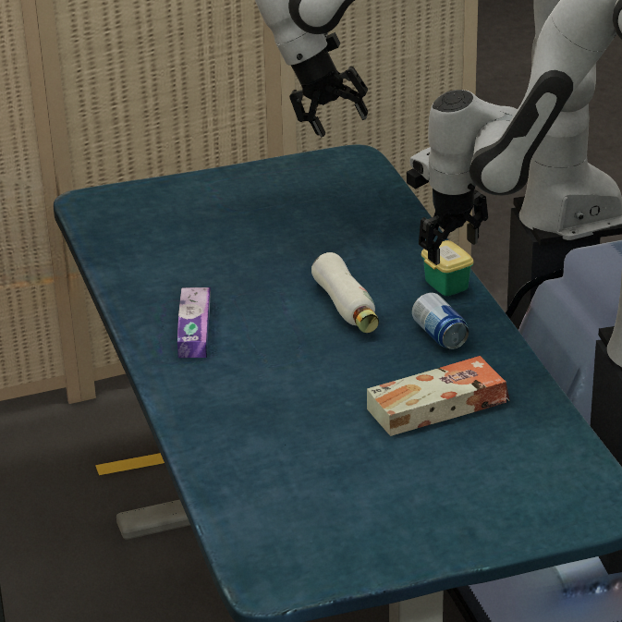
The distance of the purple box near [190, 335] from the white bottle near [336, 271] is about 1.0 feet.
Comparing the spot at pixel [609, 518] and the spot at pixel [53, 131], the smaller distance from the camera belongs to the spot at pixel [609, 518].
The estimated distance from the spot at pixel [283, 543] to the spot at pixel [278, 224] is 3.3 feet.
